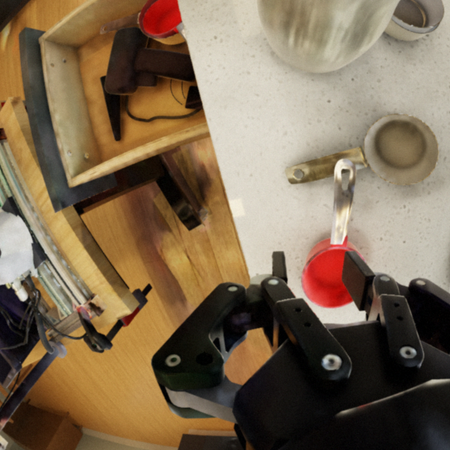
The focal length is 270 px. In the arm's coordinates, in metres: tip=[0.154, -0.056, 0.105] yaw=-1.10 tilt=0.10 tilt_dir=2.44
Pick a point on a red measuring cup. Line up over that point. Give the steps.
Red measuring cup: pixel (329, 287)
Going straight down, the gripper lands at: (306, 221)
Offset right in the picture ≈ 0.029 m
Offset up in the picture ≈ -0.067 m
Picture right, in the arm's axes = (cos(yaw), sin(yaw)) = (cos(-1.10), sin(-1.10)) = (0.454, -0.891)
Picture up, in the arm's axes = (-sin(yaw), cos(yaw)) = (0.891, 0.454)
Move = offset right × picture right + offset up × picture up = 0.029 × (0.454, -0.891) + (-0.067) × (0.891, 0.454) = (-0.047, -0.056) m
New position = tip + move = (0.154, -0.056) + (-0.047, -0.056) = (0.107, -0.112) m
Distance to move = √((-0.047)² + (-0.056)²) = 0.073 m
Already lined up (within 0.02 m)? 0.073 ≥ 0.02, so no
